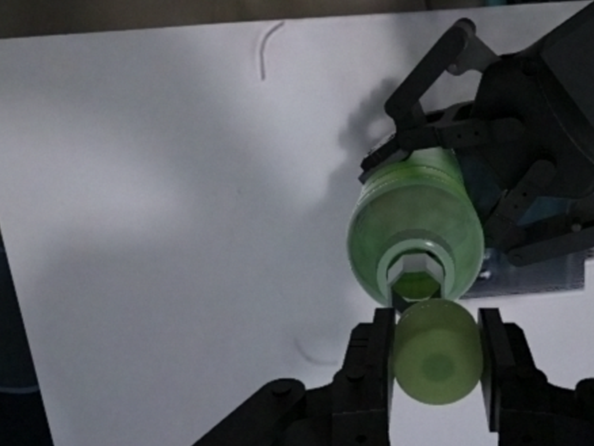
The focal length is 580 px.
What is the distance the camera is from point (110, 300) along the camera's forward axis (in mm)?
513

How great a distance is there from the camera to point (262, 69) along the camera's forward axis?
42.9 centimetres

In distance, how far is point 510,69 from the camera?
0.25 m

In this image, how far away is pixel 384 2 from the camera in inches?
43.02

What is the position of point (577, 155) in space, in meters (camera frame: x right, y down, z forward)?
(0.136, -0.033, 0.254)

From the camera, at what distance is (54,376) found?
0.55 meters

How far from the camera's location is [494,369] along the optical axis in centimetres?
15.5

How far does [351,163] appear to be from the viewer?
1.430ft

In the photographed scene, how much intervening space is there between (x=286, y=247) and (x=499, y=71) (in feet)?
0.83

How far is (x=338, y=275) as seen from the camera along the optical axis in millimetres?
466

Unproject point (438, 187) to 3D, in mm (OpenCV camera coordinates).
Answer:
(66, -17, 253)

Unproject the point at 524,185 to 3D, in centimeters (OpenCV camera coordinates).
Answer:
(11.4, -1.9, 27.0)

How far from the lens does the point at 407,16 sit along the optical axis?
394mm
